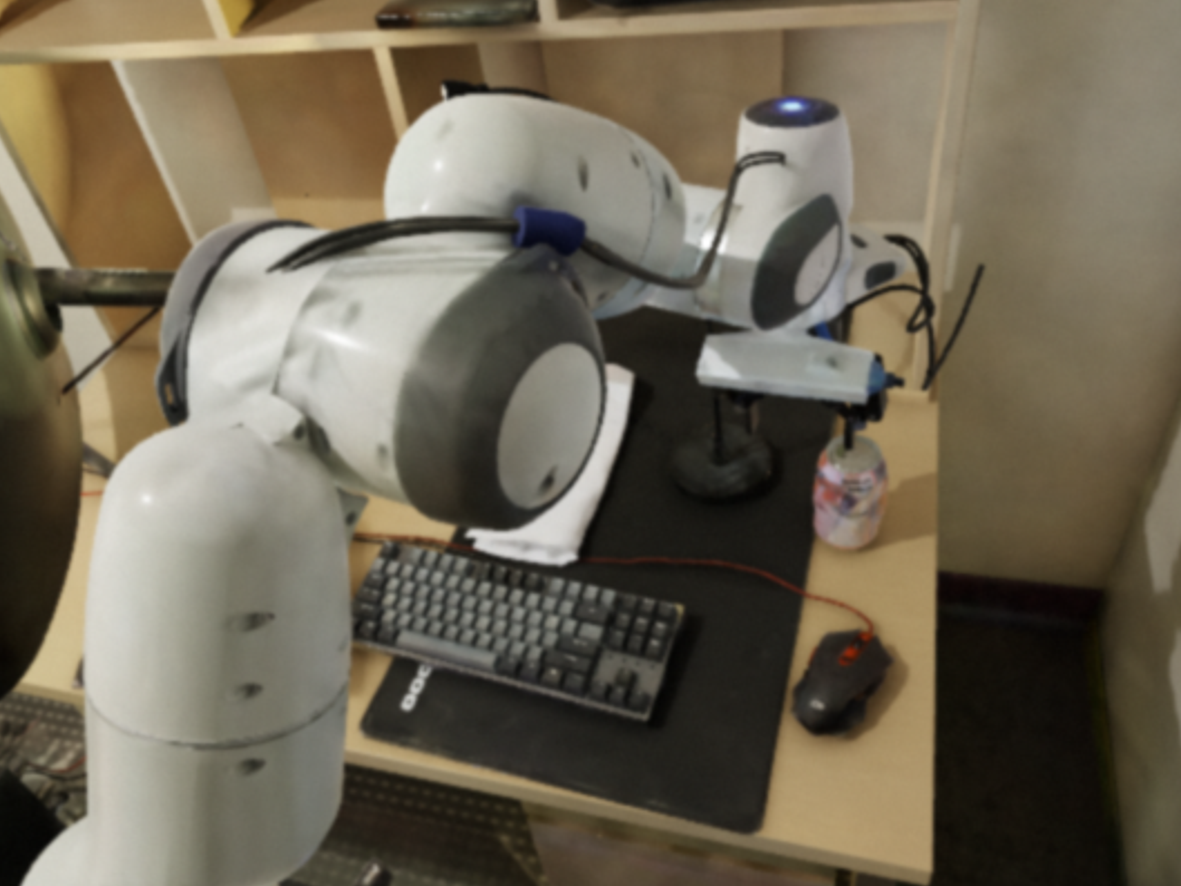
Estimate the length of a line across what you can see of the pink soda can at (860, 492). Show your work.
Actual span ≈ 7.0 cm
Edges: (815, 488), (886, 495)
Span in pixels = √((886 - 815)² + (495 - 488)²) = 71 px
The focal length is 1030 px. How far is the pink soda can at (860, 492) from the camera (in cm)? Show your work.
Depth = focal length × actual span / span in pixels = 1030 × 7.0 / 71 = 101.5 cm
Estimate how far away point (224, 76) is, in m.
1.57
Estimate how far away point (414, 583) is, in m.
1.13
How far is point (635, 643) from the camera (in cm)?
102.3
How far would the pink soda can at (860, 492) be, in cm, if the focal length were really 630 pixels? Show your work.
Depth = focal length × actual span / span in pixels = 630 × 7.0 / 71 = 62.1 cm
